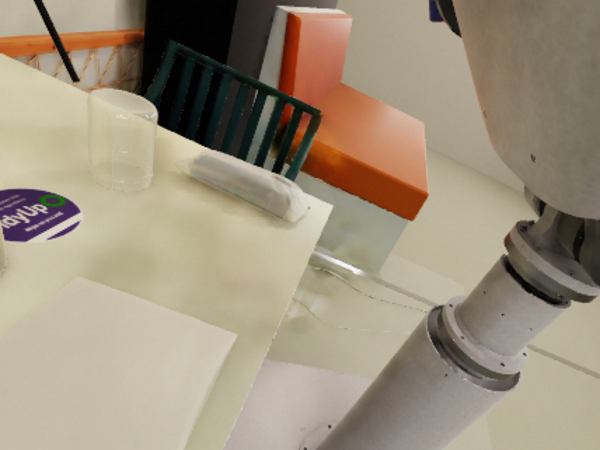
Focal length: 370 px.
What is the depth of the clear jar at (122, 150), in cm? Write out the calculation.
Physical size ≈ 15.8 cm
Edges: (122, 91), (122, 191)
Apparent size = 191 - 91 = 100 px
Distance = focal length × physical size / apparent size = 370 × 15.8 / 100 = 58.5 cm
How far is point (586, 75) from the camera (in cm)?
20.5
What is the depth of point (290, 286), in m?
0.604
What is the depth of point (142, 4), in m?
1.222
